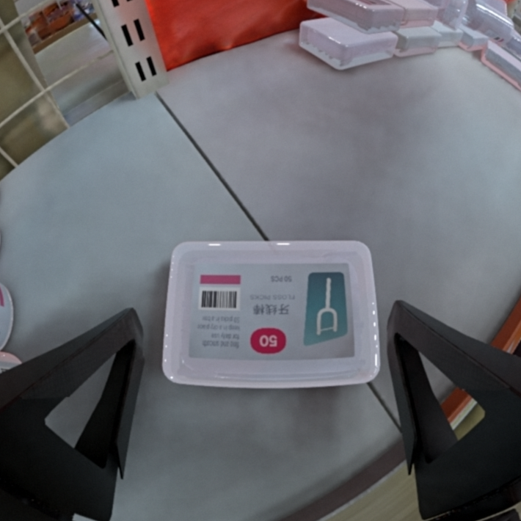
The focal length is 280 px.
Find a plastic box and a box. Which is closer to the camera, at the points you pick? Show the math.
Plastic box: pixel (284, 339), depth: about 9.6 cm
Box: pixel (370, 15), depth: about 16.1 cm
Comparison: 9.6 < 16.1
Closer to the camera: plastic box
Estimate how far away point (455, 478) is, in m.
0.043
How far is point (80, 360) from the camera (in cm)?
6.2
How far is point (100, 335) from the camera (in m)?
0.074
